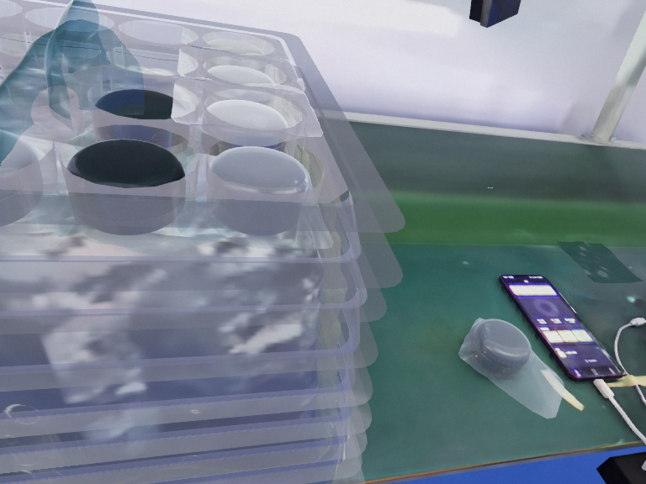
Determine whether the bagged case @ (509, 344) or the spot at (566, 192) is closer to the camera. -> The bagged case @ (509, 344) sits closer.
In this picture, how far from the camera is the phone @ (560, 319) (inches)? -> Close to 20.6 inches.
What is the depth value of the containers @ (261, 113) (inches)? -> Estimated at 11.8 inches.
